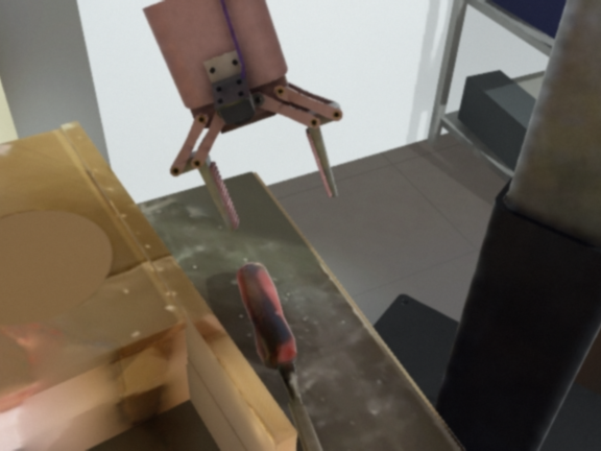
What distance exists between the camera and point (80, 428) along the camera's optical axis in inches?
20.97

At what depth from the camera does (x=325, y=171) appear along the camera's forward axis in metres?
0.564

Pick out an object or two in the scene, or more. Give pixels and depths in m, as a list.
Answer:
- chisel (282,339): 0.609 m

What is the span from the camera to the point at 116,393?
52.5 centimetres

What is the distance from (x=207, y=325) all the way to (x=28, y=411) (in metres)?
0.135

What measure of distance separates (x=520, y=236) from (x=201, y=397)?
35.2 centimetres

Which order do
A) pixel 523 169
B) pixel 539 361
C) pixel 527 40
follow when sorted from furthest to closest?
pixel 527 40, pixel 539 361, pixel 523 169

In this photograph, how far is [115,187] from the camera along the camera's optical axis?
0.610 metres

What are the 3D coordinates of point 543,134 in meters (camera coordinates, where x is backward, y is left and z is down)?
(-0.627, -0.219, -0.083)

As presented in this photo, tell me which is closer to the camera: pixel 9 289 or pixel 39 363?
pixel 39 363

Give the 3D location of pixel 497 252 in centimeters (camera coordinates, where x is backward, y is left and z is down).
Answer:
(-72.0, -20.4, 2.8)

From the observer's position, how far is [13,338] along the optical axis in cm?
48.8

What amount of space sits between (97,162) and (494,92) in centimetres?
168.2

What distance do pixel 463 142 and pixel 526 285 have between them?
1527mm

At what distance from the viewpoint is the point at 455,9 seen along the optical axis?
2.016 m

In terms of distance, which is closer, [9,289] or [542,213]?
[9,289]

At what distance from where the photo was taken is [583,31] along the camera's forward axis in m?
0.557

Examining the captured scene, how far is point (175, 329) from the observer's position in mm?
510
